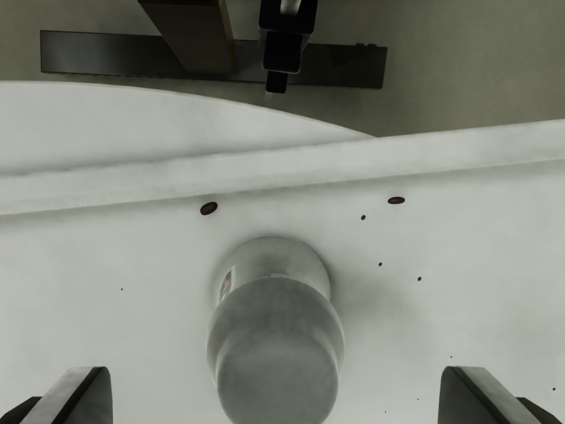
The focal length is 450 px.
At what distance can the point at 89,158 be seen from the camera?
0.166 meters

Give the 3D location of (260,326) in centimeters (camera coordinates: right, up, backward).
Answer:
(-0.5, -2.6, -10.4)

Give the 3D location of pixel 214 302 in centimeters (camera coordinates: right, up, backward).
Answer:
(-2.6, -3.4, -16.7)

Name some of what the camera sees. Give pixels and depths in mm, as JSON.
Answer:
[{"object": "grey shaker", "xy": [283, 352], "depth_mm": 99}]

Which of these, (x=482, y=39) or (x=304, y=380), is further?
(x=482, y=39)

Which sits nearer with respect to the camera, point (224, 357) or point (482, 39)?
point (224, 357)

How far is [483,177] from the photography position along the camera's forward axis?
0.167 meters

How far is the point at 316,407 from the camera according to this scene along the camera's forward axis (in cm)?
10.1

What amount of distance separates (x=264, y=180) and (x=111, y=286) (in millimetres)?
76

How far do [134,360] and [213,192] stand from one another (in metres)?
0.079

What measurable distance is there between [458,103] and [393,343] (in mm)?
818

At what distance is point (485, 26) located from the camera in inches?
34.30

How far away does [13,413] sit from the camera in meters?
0.072

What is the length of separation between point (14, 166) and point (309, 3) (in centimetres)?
12.2

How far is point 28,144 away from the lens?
0.538ft

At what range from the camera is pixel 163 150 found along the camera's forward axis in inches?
6.56

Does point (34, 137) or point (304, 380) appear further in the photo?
point (34, 137)

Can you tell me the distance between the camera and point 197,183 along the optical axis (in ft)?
0.460
